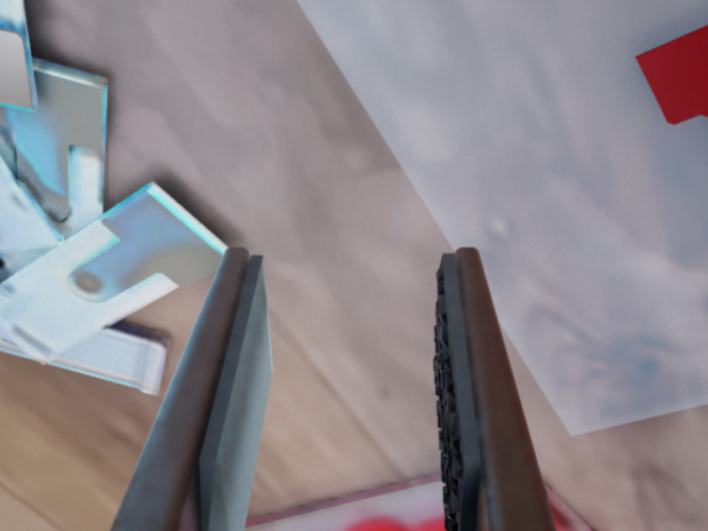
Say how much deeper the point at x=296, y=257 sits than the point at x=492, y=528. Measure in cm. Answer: 8.4
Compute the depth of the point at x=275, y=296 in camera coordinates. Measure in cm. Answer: 19.0
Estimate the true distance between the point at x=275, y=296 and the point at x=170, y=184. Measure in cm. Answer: 3.4
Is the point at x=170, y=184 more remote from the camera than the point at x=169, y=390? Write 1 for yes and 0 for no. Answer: 1
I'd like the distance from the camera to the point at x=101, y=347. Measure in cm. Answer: 20.7
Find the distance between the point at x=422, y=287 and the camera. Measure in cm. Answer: 18.1
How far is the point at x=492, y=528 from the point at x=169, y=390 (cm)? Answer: 4.6
